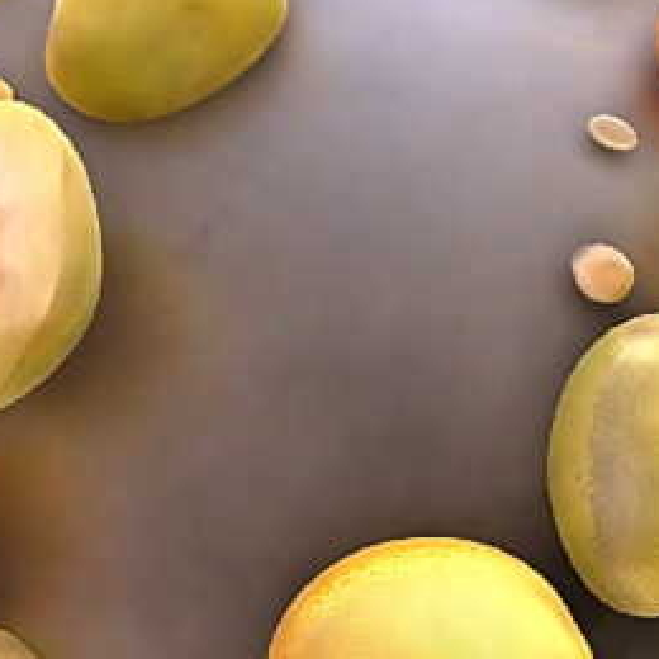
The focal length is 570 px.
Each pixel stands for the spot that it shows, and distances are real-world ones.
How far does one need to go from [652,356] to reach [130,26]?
4.99 inches

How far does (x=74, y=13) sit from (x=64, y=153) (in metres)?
0.05

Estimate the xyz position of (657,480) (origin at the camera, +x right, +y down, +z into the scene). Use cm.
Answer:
(5.1, 2.2, 7.6)

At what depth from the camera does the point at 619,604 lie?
0.276 ft

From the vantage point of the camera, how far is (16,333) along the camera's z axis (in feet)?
0.28

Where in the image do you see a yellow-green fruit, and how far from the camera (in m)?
[639, 485], 0.078 m

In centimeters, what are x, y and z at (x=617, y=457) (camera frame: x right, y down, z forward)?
(4.7, 2.0, 8.3)

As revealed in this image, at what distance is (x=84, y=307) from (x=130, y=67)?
62mm

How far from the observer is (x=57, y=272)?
0.09 m

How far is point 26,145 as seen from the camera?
9.3 centimetres

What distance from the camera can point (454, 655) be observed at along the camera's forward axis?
68 millimetres

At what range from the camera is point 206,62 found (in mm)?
124

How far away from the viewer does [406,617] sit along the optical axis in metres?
0.07

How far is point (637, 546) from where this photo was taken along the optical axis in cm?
7.7
